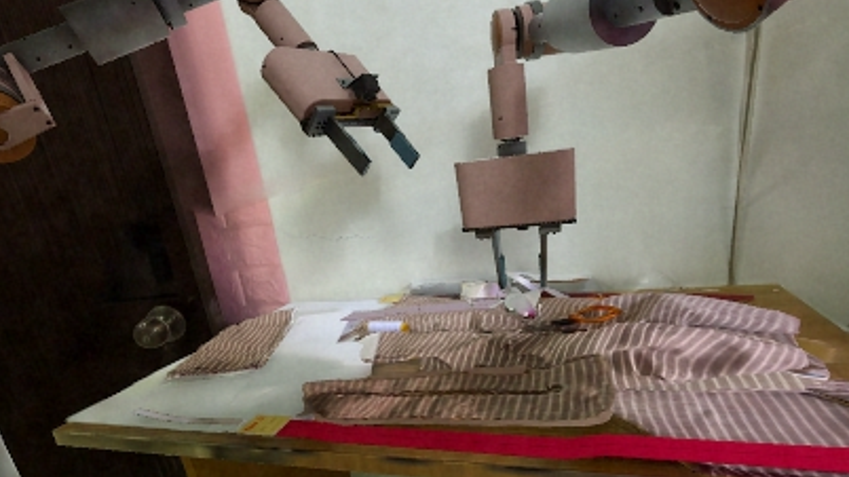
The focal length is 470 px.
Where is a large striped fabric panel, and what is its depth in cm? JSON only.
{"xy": [693, 378], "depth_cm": 40.1}
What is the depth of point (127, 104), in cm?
77.3
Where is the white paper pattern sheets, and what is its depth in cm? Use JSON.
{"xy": [144, 393], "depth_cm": 56.8}
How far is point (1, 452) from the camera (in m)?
0.146
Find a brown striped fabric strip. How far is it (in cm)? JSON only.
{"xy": [520, 395], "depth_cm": 44.2}
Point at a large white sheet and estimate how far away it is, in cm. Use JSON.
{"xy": [294, 355], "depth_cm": 62.2}
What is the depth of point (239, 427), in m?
0.456
